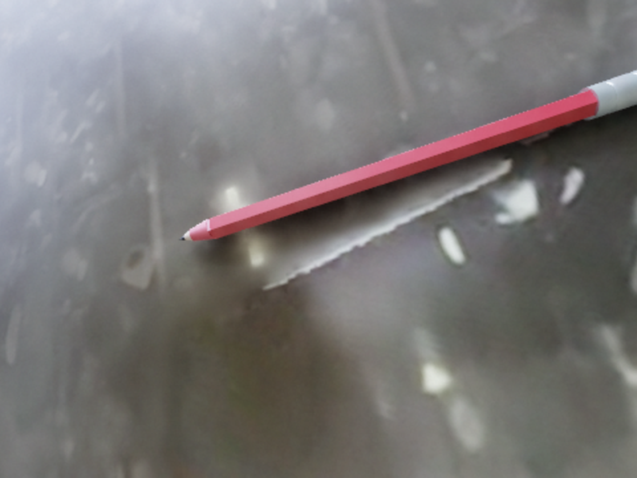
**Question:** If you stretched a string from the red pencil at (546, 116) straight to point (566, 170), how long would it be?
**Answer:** Approx. 0.015 metres

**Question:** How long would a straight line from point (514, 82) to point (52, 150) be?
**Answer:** Approx. 0.161 metres

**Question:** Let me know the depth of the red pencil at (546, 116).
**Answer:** Approx. 0.074 metres

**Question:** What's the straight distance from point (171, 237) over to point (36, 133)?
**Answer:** Approx. 0.082 metres

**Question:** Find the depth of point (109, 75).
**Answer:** Approx. 0.122 metres

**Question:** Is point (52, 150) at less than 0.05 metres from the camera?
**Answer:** No

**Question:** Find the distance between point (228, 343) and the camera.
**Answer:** Approx. 0.086 metres

